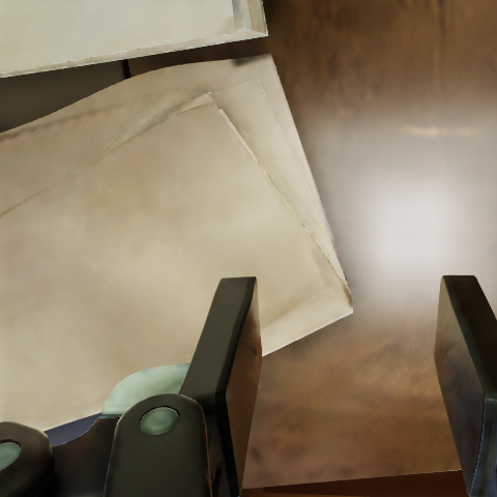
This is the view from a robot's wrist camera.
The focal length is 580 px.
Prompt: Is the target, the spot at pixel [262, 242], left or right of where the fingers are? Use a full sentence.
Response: To reach the spot at pixel [262, 242], the hand has to go left.

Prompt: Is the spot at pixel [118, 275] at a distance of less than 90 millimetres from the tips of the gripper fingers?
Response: No.

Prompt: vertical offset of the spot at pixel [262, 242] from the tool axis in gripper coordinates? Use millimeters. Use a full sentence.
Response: The up/down offset of the spot at pixel [262, 242] from the tool axis, in gripper coordinates, is 25 millimetres down.

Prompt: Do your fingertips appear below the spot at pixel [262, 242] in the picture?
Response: Yes.

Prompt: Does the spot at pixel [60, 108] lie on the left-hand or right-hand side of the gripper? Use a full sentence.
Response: Horizontally, the spot at pixel [60, 108] is offset from the gripper to the left.

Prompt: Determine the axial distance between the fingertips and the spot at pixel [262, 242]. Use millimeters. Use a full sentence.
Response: In the pointing direction, the distance still to close between the jaws and the spot at pixel [262, 242] is 89 millimetres.

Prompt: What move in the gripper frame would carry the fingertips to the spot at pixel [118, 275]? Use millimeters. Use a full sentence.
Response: The fingertips will meet the spot at pixel [118, 275] after a gripper-frame move of 85 millimetres left, 40 millimetres down and 92 millimetres forward.

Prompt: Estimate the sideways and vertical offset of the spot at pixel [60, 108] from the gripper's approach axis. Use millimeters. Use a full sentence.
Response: In the gripper's own frame, pointing the fingers straight at the spot at pixel [60, 108] calls for a shift of 97 millimetres left and 23 millimetres up.

